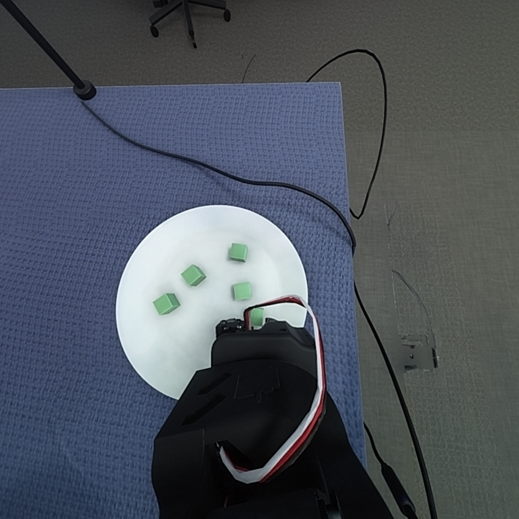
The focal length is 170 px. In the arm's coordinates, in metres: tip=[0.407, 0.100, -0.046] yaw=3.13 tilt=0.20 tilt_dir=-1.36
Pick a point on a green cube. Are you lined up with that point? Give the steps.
Green cube: pixel (169, 302)
Where the gripper would land: (255, 318)
Offset right in the picture ~ -0.108 m
Offset up in the picture ~ 0.019 m
Picture right, in the arm's axes = (cos(yaw), sin(yaw)) = (cos(3.13), sin(3.13)) = (-1.000, 0.012)
Picture up, in the arm's axes = (-sin(yaw), cos(yaw)) = (-0.012, -1.000)
Move = offset right * picture right + offset up * picture up = -0.108 * (-1.000, 0.012) + 0.019 * (-0.012, -1.000) = (0.108, -0.020) m
Target = tip + move = (0.407, 0.100) + (0.108, -0.020) = (0.515, 0.080) m
Distance to move = sqrt(0.108**2 + (-0.020)**2) = 0.110 m
Lined up (within 0.02 m)? 0.110 >= 0.02, so no
